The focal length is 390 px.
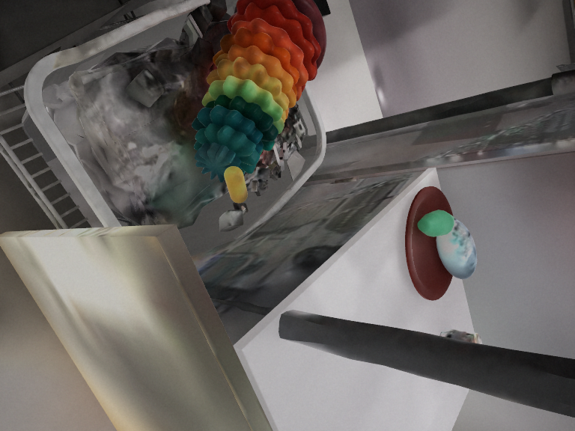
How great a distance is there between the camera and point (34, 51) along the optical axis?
39.5 cm

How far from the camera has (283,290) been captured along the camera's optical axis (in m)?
0.36

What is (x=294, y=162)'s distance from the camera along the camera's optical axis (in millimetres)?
642

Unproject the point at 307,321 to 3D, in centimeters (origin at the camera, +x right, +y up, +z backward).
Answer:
(1.5, -8.0, -29.3)

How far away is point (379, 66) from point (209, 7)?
1.01 meters

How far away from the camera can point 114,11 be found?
1.531 ft

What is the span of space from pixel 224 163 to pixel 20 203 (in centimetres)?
38.2

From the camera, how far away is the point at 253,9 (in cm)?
50.4

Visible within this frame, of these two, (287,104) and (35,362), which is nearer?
(287,104)

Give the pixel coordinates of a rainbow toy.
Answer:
(269, 46)

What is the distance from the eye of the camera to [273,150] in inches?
24.82

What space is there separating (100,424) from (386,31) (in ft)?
4.88

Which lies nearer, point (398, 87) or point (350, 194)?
point (350, 194)

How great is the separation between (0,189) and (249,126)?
0.42 m

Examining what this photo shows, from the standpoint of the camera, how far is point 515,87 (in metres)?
0.57

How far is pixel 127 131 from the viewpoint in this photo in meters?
0.46

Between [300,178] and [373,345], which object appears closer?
[373,345]

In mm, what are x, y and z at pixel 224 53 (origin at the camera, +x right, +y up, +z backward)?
(-83, 213, -508)
